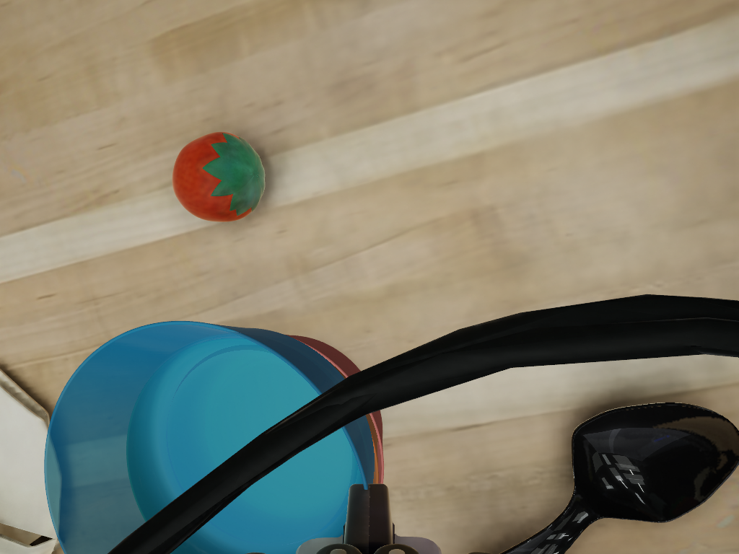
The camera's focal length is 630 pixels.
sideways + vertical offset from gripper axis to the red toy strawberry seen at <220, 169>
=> To center the red toy strawberry seen at <220, 169> on the tool axis, the gripper moves 6.9 cm to the left and 11.2 cm up.
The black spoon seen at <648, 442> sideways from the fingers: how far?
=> I need to move sideways to line up with the black spoon seen at <648, 442>, and the move is 12.8 cm to the right.
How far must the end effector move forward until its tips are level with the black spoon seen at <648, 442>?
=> Looking down the gripper's axis, the fingertips are behind the black spoon seen at <648, 442> by 9.2 cm.
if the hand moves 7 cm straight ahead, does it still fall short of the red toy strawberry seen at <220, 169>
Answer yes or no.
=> yes
